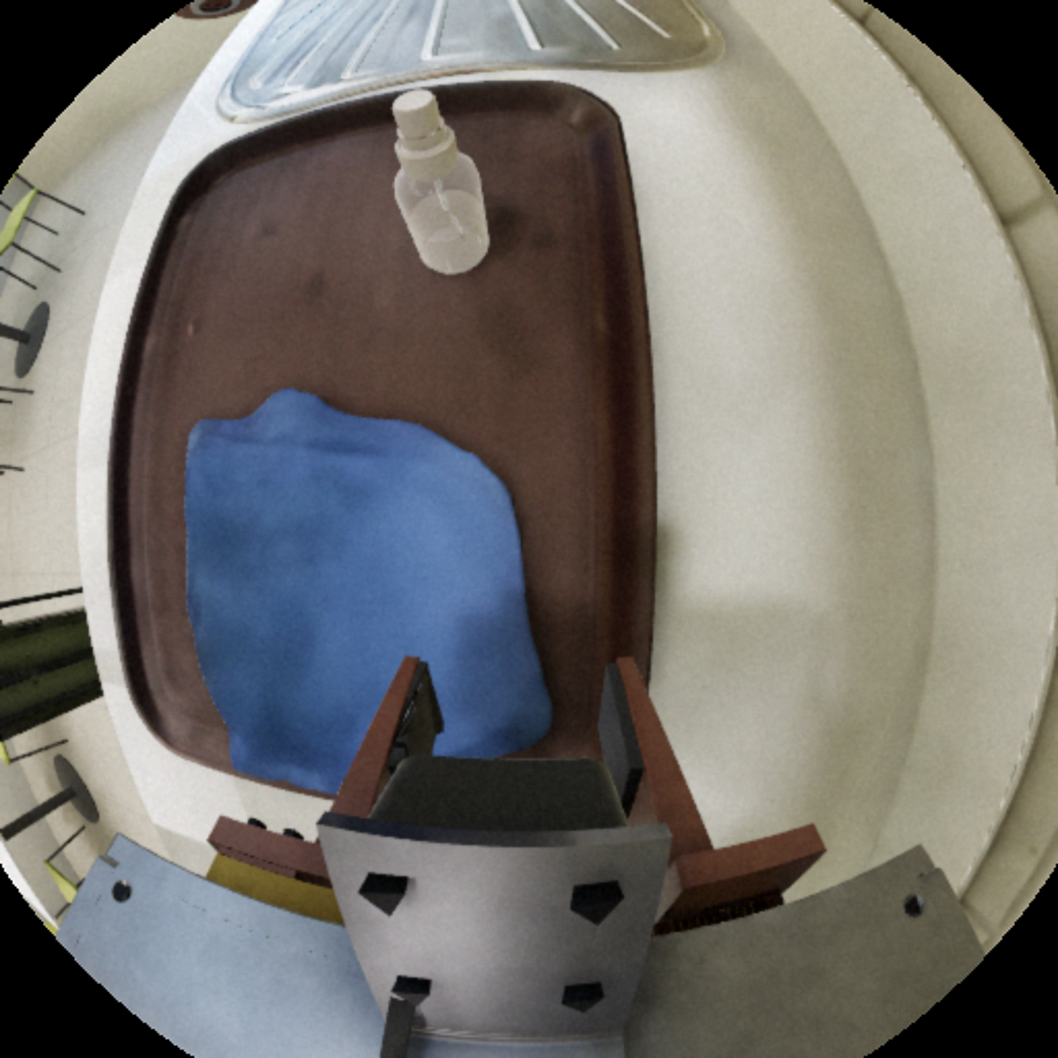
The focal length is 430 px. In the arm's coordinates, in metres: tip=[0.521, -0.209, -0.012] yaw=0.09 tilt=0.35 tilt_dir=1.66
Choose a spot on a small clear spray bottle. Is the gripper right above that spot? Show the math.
Small clear spray bottle: pixel (428, 209)
Spot straight below the gripper: (522, 633)
Error right in the image ≈ -0.035 m
Error up in the image ≈ 0.168 m
Image right, in the arm's axes = (cos(yaw), sin(yaw)) = (cos(0.09), sin(0.09)) = (0.996, 0.090)
Image up, in the arm's axes = (-sin(yaw), cos(yaw)) = (-0.090, 0.996)
Move = error right × image right + error up × image up = -0.035 × (0.996, 0.090) + 0.168 × (-0.090, 0.996) = (-0.050, 0.164) m
New position = tip + move = (0.521, -0.209) + (-0.050, 0.164) = (0.471, -0.045) m
Distance to move = √((-0.050)² + 0.164²) = 0.171 m
Lined up (within 0.02 m)? 0.171 ≥ 0.02, so no
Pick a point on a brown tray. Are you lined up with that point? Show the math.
Brown tray: pixel (302, 265)
Spot straight below the gripper: (522, 633)
Error right in the image ≈ -0.121 m
Error up in the image ≈ 0.189 m
Image right, in the arm's axes = (cos(yaw), sin(yaw)) = (cos(0.09), sin(0.09)) = (0.996, 0.090)
Image up, in the arm's axes = (-sin(yaw), cos(yaw)) = (-0.090, 0.996)
Move = error right × image right + error up × image up = -0.121 × (0.996, 0.090) + 0.189 × (-0.090, 0.996) = (-0.138, 0.177) m
New position = tip + move = (0.521, -0.209) + (-0.138, 0.177) = (0.383, -0.032) m
Distance to move = √((-0.138)² + 0.177²) = 0.224 m
Lined up (within 0.02 m)? 0.224 ≥ 0.02, so no
